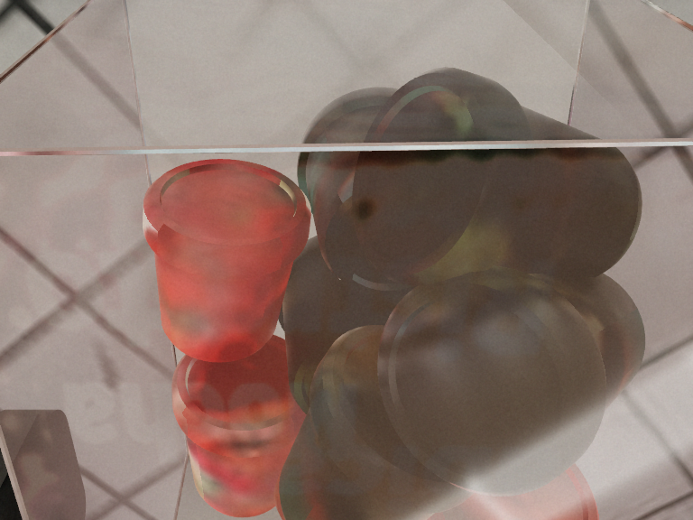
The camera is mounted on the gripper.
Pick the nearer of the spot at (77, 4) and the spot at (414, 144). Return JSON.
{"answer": "spot at (414, 144)"}
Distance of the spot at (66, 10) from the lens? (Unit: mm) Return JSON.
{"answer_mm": 131}
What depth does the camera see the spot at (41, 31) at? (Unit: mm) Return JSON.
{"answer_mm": 133}
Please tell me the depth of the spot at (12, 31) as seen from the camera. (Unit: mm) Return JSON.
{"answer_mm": 133}
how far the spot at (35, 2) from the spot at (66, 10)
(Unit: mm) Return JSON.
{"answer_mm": 5}
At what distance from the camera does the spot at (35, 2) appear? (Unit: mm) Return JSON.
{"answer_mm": 131}
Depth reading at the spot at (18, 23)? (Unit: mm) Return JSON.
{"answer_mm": 132}
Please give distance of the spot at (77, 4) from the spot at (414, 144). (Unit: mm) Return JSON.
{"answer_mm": 93}
